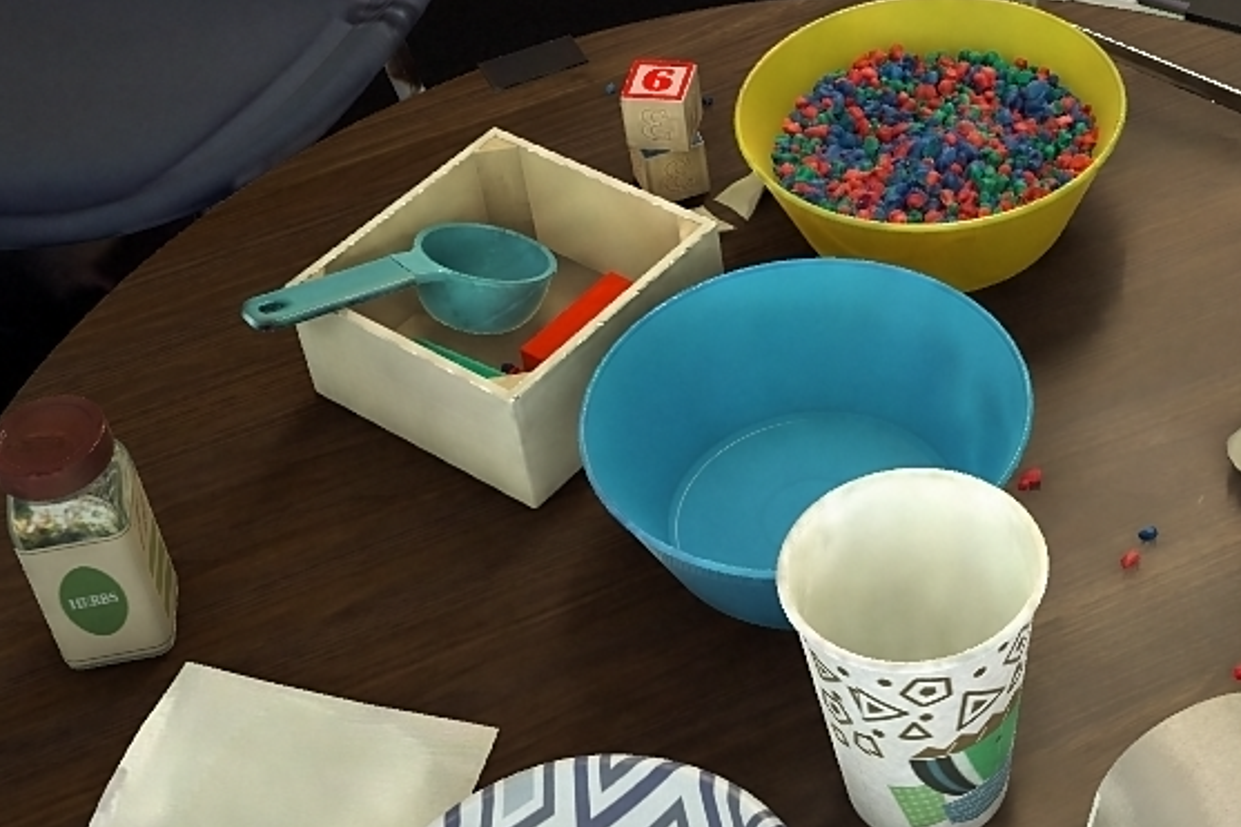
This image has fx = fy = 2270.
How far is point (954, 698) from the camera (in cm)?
73.3
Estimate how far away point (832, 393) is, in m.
0.955
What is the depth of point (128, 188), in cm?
213.4
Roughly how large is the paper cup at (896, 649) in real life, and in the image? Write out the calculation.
Physical size ≈ 12.9 cm
Edges: (864, 819), (932, 468)
Size in the image = sqrt((932 - 864)^2 + (819 - 468)^2) = 358 px
